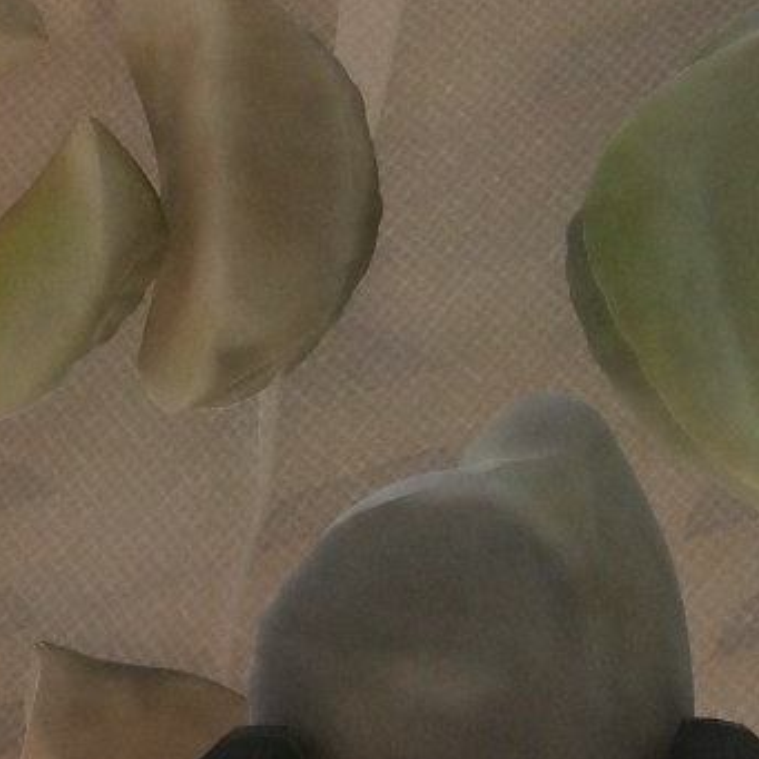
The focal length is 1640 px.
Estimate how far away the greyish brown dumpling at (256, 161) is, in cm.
18.8
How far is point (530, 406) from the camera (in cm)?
11.3
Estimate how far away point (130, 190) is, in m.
0.177
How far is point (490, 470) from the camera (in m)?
0.096
